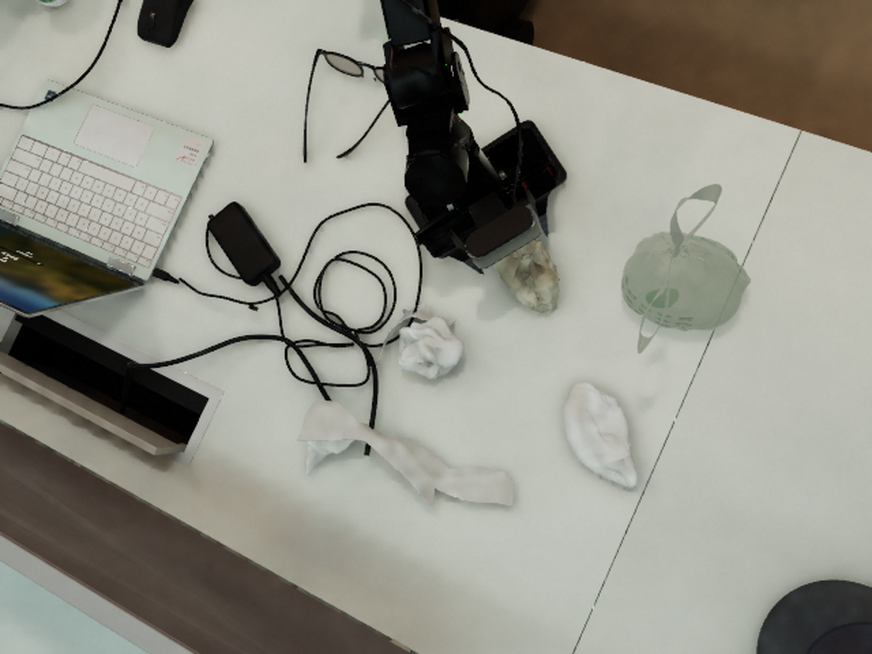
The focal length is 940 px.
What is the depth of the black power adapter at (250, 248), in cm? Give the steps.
Real span ≈ 5.3 cm
Edges: (230, 262), (265, 239)
Span in pixels = √((265 - 230)² + (262 - 239)²) = 42 px
Distance from the camera = focal length × real span / span in pixels = 940 × 5.3 / 42 = 118.6 cm
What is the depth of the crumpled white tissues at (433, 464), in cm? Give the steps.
Real span ≈ 25.0 cm
Edges: (300, 433), (513, 484)
Span in pixels = √((513 - 300)² + (484 - 433)²) = 219 px
Distance from the camera = focal length × real span / span in pixels = 940 × 25.0 / 219 = 107.3 cm
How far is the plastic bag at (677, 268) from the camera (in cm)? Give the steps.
Real span ≈ 12.1 cm
Edges: (621, 286), (731, 251)
Span in pixels = √((731 - 621)² + (286 - 251)²) = 115 px
Distance from the camera = focal length × real span / span in pixels = 940 × 12.1 / 115 = 98.9 cm
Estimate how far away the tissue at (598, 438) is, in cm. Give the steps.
Real span ≈ 10.6 cm
Edges: (588, 382), (605, 478)
Span in pixels = √((605 - 588)² + (478 - 382)²) = 97 px
Distance from the camera = focal length × real span / span in pixels = 940 × 10.6 / 97 = 102.7 cm
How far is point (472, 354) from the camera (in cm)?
111.6
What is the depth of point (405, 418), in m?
1.122
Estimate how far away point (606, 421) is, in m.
1.035
